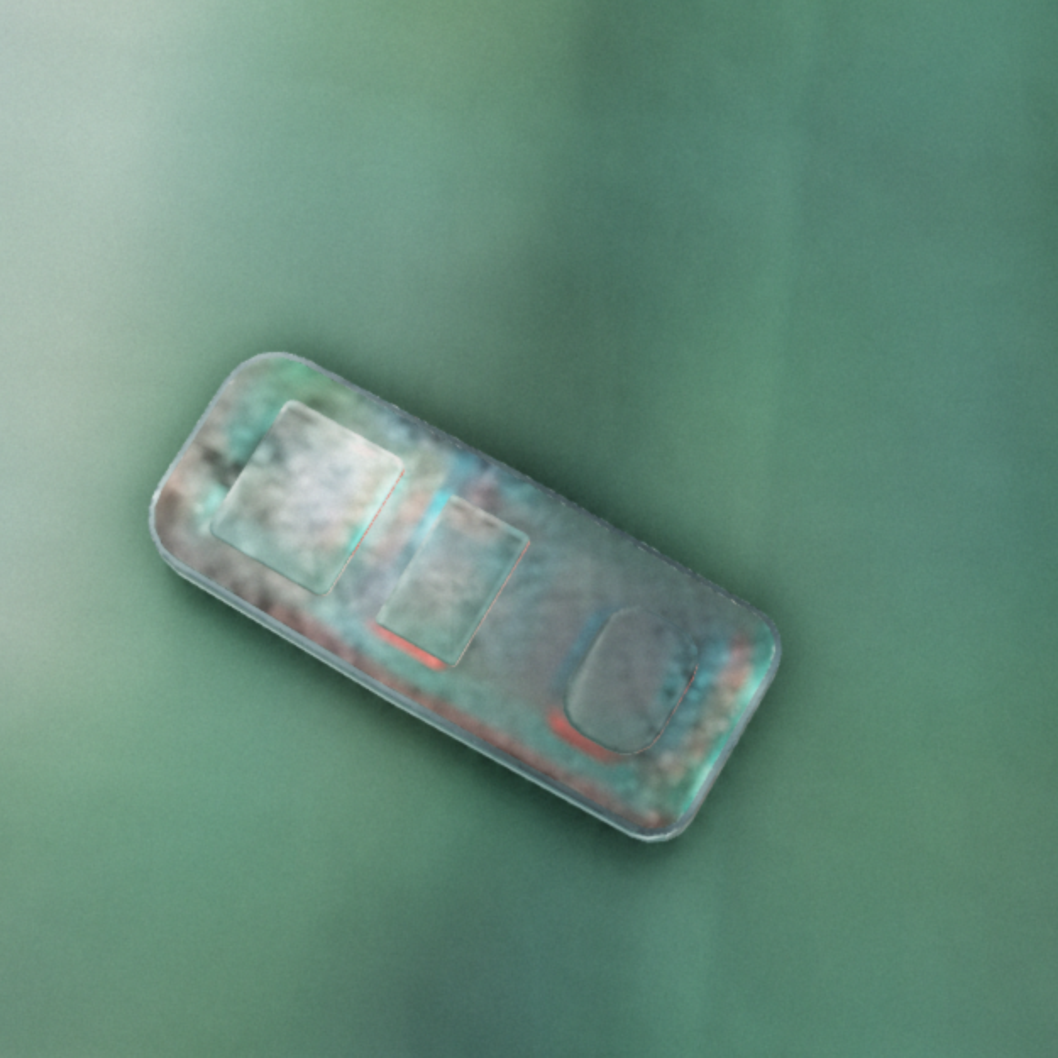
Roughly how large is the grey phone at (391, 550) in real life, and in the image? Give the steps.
Real size ≈ 11.6 cm
Edge pixels: (189, 435), (734, 746)
Size in pixels = sqrt((734 - 189)^2 + (746 - 435)^2) = 627 px
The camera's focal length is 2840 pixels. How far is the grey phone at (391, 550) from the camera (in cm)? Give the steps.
Depth = focal length * real size / size in pixels = 2840 * 11.6 / 627 = 52.5 cm
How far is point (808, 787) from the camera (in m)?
0.51
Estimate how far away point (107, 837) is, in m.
0.52
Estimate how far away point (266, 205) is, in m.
0.56
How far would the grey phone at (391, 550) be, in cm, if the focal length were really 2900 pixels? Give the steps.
Depth = focal length * real size / size in pixels = 2900 * 11.6 / 627 = 53.7 cm
